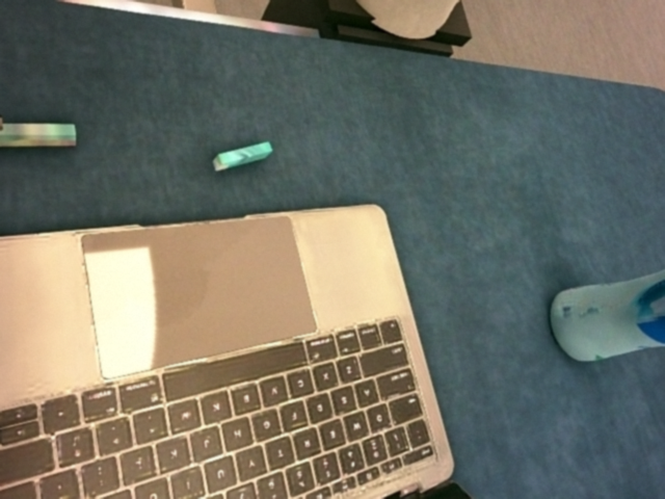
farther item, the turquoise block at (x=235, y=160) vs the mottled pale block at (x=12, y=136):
The turquoise block.
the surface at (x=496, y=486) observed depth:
15.2 inches.
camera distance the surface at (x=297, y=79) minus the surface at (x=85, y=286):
5.1 inches.
